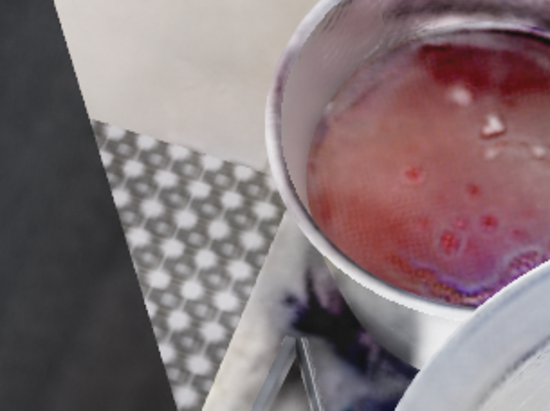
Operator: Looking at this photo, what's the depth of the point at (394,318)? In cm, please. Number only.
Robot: 64.3
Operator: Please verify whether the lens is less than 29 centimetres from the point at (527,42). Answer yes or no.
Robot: No
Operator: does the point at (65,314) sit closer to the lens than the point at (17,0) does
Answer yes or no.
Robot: No
